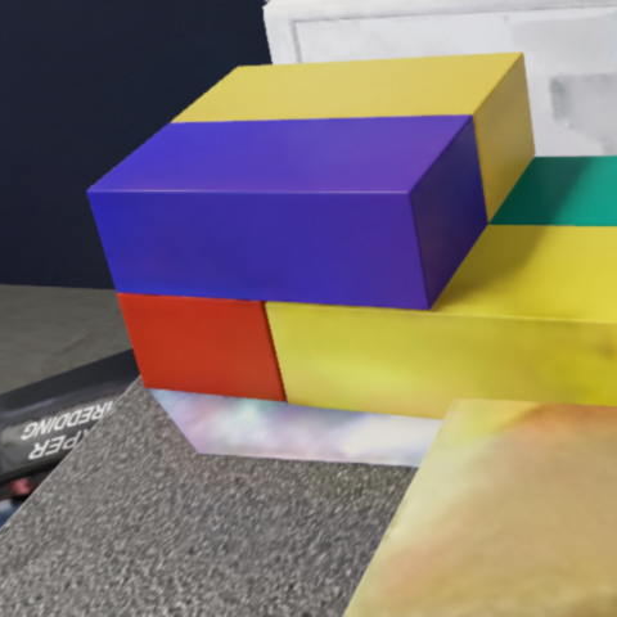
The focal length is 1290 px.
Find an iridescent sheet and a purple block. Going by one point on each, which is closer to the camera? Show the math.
Iridescent sheet: pixel (226, 419), depth ≈ 71.7 cm
Purple block: pixel (265, 201), depth ≈ 65.1 cm
Compare the depths: 65.1 < 71.7
Closer: purple block
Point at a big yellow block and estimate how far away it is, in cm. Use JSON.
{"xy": [496, 118], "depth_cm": 70.6}
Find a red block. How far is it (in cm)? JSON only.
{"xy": [211, 343], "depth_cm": 72.1}
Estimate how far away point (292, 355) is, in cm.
69.5
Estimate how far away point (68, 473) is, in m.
0.71
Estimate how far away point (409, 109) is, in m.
0.70
